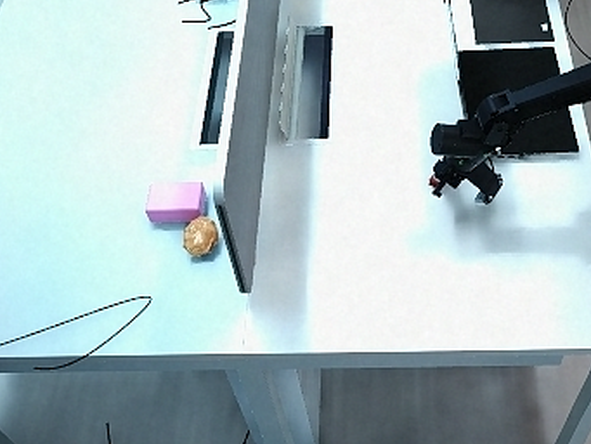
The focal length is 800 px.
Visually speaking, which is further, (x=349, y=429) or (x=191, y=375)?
(x=191, y=375)

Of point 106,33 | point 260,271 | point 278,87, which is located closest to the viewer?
point 260,271

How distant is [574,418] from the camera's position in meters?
1.704

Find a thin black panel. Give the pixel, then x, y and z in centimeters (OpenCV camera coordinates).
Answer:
(515, 7), at (54.0, -52.6, 192.0)

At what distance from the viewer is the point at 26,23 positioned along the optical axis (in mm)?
2075

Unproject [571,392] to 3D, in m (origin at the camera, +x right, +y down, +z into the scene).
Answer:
(0.742, 0.460, 2.105)

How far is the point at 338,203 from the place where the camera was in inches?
64.15

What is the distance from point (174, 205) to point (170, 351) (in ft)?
0.996

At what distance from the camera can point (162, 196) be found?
5.354 ft

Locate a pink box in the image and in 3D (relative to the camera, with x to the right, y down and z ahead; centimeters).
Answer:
[179, 205], at (-23.1, -3.3, 161.4)

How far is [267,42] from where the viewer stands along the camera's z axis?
1.762 m

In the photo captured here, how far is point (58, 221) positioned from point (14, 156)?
0.226 m

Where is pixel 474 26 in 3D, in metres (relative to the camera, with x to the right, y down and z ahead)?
(0.431, -0.471, 1.895)

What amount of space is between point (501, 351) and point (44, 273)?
35.18 inches

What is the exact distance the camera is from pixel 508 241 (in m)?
1.529

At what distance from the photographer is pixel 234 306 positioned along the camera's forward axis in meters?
1.514

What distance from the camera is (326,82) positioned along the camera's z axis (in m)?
1.842

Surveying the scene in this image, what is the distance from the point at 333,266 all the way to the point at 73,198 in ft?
1.907

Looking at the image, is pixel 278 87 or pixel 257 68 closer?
pixel 257 68
